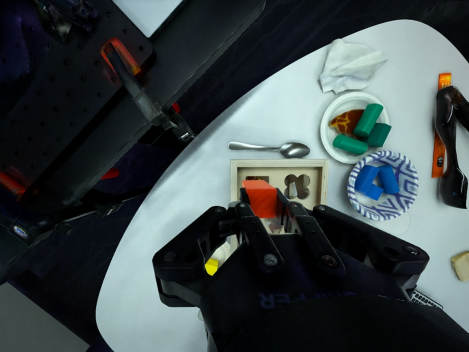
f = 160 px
**Set the gripper width for the crumpled tissue: how wide is it (centimetres)? Format: JSON**
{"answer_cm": 10.5}

**closer one? the orange strip seen at (436,173) / the crumpled tissue
Format: JSON**
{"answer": "crumpled tissue"}

